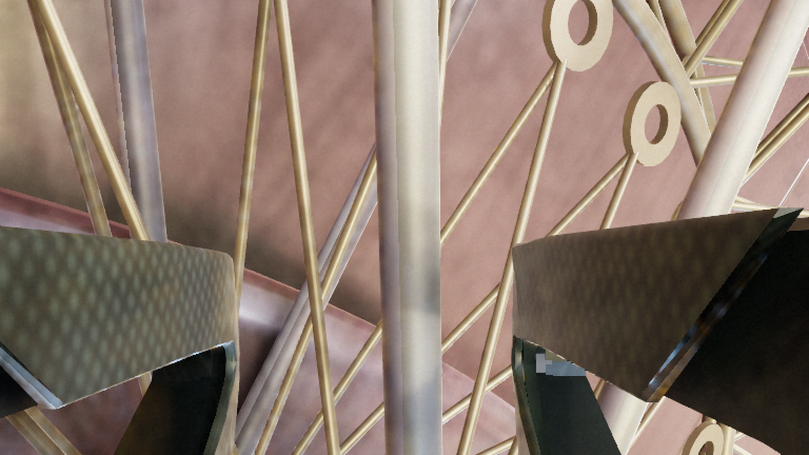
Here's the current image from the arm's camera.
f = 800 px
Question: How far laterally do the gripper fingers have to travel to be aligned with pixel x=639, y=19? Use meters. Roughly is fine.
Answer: I'd say 0.05 meters right.

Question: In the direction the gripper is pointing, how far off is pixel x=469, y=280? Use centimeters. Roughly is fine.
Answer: 18 centimeters forward.

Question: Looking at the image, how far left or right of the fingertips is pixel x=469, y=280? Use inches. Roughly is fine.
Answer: 1 inch right, approximately.

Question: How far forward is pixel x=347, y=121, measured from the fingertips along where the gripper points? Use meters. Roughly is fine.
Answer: About 0.15 meters along the axis.

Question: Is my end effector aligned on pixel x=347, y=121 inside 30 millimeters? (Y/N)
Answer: Y.

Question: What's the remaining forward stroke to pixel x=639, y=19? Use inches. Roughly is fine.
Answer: Roughly 3 inches.

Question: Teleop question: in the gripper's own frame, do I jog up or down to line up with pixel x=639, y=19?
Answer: Go up.

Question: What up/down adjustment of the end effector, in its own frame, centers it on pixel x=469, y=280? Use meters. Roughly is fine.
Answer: Move the gripper 0.06 meters down.

